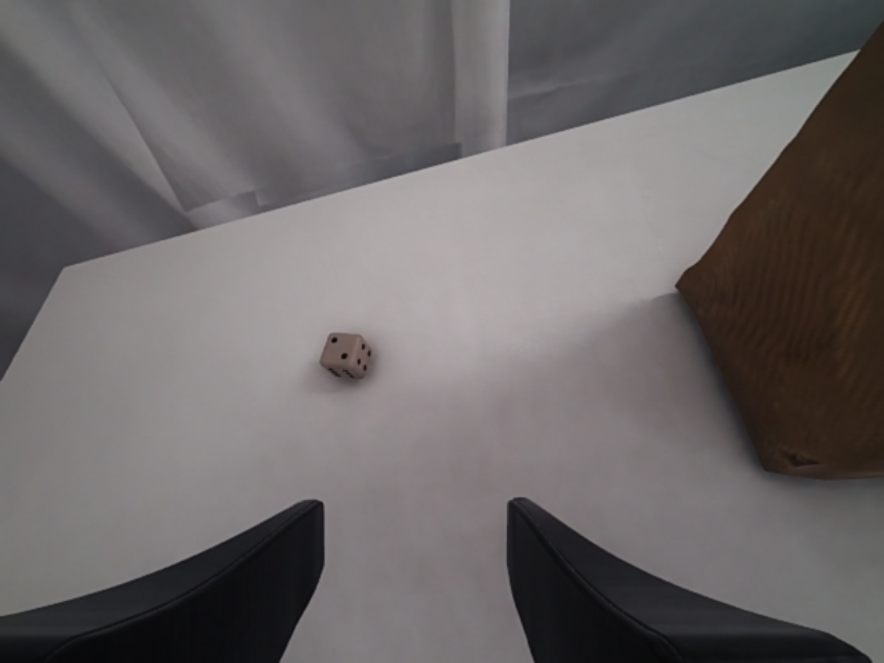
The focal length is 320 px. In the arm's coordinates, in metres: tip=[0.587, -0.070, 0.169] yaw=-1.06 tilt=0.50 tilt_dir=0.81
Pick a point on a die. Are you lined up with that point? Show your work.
Die: pixel (340, 347)
Where the gripper would land: (461, 519)
Error right in the picture ≈ -0.088 m
Error up in the picture ≈ 0.117 m
Picture right, in the arm's axes = (cos(yaw), sin(yaw)) = (cos(-1.06), sin(-1.06)) = (0.489, -0.872)
Picture up, in the arm's axes = (-sin(yaw), cos(yaw)) = (0.872, 0.489)
Move = error right × picture right + error up × picture up = -0.088 × (0.489, -0.872) + 0.117 × (0.872, 0.489) = (0.059, 0.134) m
Target = tip + move = (0.587, -0.070) + (0.059, 0.134) = (0.646, 0.064) m
Length of the move = √(0.059² + 0.134²) = 0.146 m
Lined up (within 0.02 m)? 0.146 ≥ 0.02, so no
